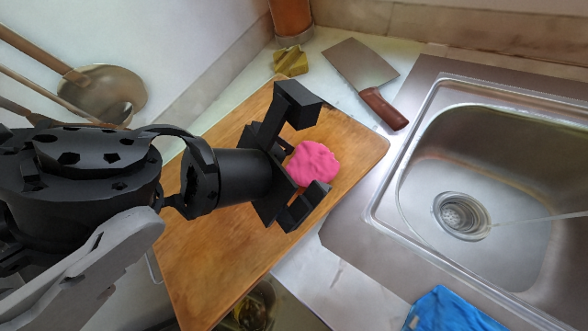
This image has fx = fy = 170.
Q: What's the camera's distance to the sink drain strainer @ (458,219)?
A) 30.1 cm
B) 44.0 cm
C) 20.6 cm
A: B
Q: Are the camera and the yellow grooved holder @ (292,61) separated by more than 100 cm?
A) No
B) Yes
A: A
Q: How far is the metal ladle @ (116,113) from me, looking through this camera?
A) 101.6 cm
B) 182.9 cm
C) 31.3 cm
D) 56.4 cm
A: C
